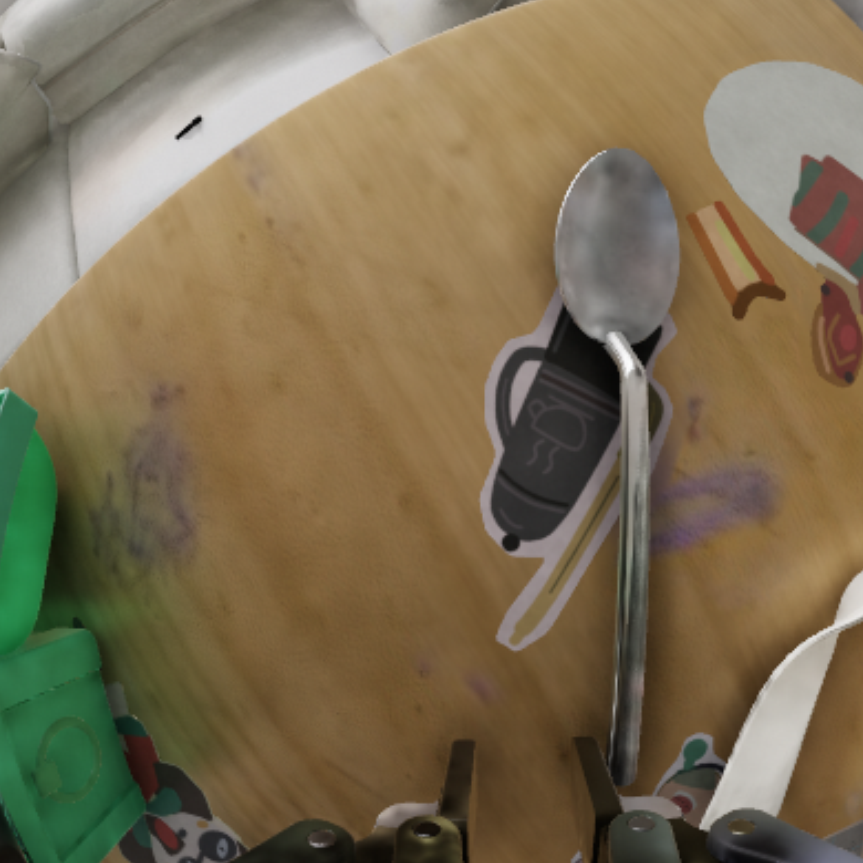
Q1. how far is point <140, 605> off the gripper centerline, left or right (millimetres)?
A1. left 116 millimetres

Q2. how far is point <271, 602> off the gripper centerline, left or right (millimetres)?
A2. left 68 millimetres

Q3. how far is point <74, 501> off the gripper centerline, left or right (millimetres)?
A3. left 145 millimetres

